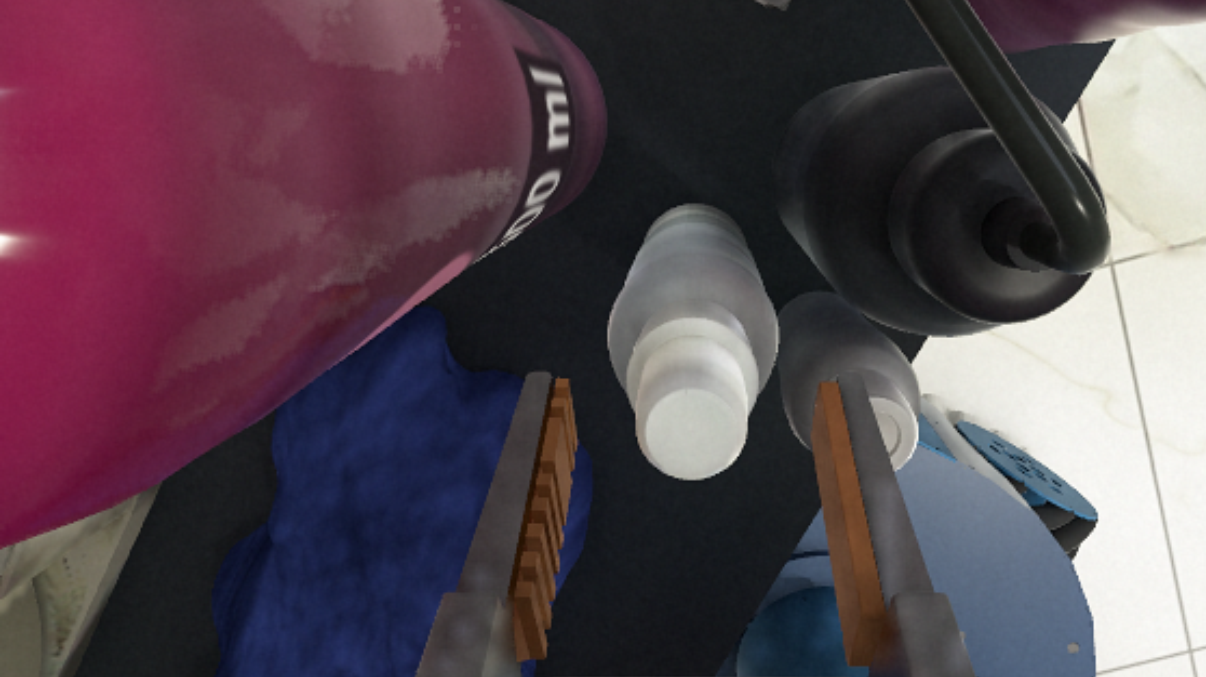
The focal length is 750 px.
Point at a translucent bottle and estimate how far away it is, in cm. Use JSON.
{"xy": [690, 239], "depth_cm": 17.2}
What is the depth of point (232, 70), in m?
0.050
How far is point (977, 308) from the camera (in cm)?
12.6
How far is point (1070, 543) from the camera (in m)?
0.854
